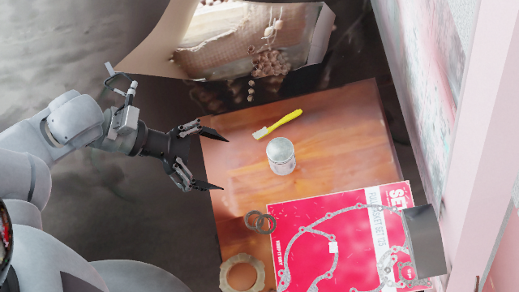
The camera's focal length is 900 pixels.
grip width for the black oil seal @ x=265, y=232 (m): 0.04
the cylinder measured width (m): 0.05
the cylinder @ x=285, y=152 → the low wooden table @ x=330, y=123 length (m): 0.15
